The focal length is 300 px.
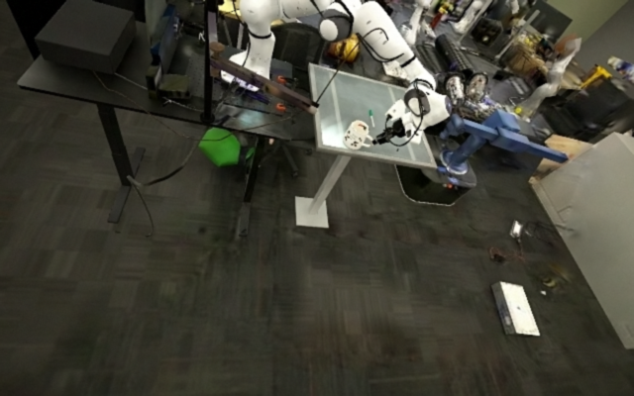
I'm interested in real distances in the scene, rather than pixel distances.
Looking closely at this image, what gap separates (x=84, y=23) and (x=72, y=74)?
0.766 feet

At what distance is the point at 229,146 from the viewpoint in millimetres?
2349

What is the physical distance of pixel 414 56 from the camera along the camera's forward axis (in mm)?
1107

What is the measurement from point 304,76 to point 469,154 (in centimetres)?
160.7

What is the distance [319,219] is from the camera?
2.457m

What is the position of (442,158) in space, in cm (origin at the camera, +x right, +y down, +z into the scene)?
(117.6, -36.7, 281.3)

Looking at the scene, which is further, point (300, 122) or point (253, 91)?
point (300, 122)

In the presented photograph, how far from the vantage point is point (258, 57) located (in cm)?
128.7

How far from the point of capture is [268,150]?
8.371 feet

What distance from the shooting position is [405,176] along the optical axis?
2900mm

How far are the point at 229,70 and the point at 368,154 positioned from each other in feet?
2.715

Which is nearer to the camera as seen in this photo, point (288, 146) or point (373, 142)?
point (373, 142)

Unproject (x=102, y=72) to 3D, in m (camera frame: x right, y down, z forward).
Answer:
(-0.876, -0.512, 1.224)

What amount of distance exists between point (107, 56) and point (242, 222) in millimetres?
1249

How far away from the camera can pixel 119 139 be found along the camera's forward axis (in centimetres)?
172.0

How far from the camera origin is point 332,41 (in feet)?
3.369

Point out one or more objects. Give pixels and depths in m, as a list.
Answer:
- white mug [357, 136]: 1.356 m

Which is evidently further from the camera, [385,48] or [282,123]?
[282,123]
